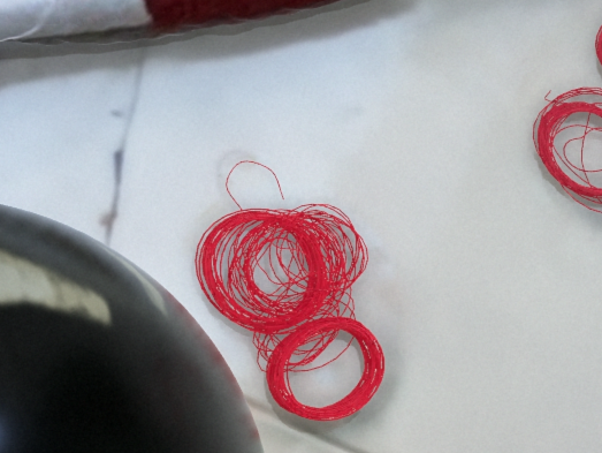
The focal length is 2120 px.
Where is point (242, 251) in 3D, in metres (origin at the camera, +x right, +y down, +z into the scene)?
(-0.023, 0.010, 0.842)

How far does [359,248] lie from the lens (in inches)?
33.24

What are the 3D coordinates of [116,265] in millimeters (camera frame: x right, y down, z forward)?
(-60, 13, 692)

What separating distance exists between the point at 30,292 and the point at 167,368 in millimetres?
50

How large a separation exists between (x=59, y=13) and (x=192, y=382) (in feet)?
0.780

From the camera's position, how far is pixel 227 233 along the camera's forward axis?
84.3 centimetres

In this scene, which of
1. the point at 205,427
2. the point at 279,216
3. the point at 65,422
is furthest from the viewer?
the point at 279,216

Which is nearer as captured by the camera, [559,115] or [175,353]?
[175,353]

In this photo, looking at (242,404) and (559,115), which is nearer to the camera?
(242,404)

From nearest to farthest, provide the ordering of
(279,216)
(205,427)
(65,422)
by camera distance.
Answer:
(65,422) < (205,427) < (279,216)

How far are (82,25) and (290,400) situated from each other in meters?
0.176

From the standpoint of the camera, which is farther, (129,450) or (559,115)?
(559,115)

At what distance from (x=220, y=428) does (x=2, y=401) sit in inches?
3.38

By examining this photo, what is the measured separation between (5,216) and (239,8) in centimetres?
20.8

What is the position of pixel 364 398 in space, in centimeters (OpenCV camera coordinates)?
(2.4, 6.6, 81.9)

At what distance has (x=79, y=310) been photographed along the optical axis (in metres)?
0.651

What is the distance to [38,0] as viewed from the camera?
0.855 metres

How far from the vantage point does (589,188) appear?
84.7 centimetres

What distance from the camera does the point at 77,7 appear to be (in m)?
0.856

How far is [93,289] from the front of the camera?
0.664 meters

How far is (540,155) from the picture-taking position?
2.807ft

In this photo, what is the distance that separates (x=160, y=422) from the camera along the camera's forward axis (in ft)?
2.124
